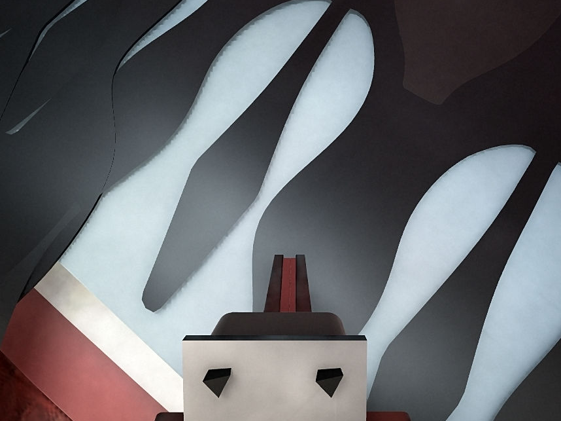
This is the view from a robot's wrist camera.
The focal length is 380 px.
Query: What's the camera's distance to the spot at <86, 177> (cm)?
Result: Somewhere near 20.8 cm.
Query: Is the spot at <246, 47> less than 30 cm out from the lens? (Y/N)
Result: Y
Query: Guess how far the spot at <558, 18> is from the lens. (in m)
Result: The camera is 0.232 m from the spot at <558, 18>.
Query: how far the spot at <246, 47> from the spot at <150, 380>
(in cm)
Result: Looks like 20.0 cm.
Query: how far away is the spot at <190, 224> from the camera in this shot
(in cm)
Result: I'd say 19.8 cm.
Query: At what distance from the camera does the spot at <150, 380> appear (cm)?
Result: Close to 21.2 cm.
